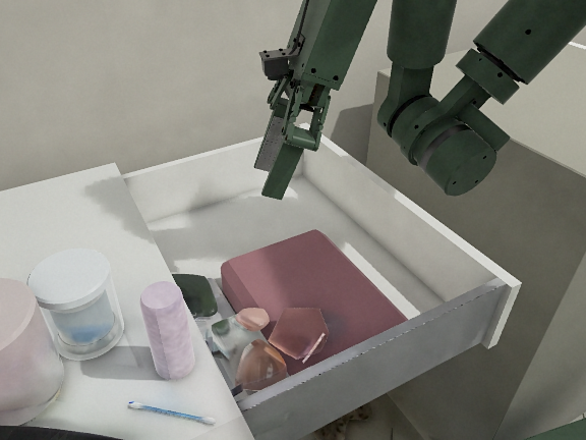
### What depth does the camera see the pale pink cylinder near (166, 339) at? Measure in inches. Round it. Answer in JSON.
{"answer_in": 17}

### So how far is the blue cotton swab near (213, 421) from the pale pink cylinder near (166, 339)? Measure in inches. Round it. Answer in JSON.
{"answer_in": 3}

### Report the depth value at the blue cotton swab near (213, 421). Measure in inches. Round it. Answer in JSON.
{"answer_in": 17}

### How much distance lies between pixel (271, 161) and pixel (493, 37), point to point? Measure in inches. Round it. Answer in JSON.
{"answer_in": 11}

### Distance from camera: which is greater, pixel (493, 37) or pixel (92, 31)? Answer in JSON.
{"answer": "pixel (92, 31)"}

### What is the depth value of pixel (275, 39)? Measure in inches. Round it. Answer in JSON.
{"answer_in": 33}

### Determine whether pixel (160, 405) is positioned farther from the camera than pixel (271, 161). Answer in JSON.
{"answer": false}

